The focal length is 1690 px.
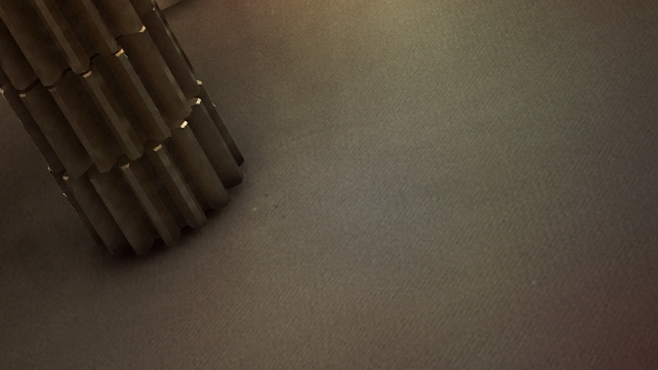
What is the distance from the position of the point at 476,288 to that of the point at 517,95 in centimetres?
6.6

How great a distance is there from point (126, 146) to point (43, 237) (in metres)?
0.057

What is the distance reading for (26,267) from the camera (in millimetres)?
425

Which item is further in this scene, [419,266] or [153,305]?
[153,305]

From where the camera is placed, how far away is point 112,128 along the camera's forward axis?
0.386 metres

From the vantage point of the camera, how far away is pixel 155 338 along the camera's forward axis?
0.378 metres

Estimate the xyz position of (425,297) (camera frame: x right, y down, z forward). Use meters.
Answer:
(0.020, 0.023, 0.350)

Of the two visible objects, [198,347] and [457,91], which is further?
[457,91]

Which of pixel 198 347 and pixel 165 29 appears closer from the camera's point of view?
pixel 198 347

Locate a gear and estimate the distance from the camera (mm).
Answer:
(115,106), 384 mm

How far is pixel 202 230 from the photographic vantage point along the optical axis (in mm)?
404

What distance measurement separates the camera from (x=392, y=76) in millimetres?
423

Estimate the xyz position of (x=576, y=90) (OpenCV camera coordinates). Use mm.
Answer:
(56, -22, 385)

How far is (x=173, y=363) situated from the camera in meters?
0.368

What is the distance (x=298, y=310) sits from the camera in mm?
364

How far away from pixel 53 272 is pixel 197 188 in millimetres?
43

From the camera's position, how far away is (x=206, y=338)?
0.370 metres

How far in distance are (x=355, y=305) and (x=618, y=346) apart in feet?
0.212
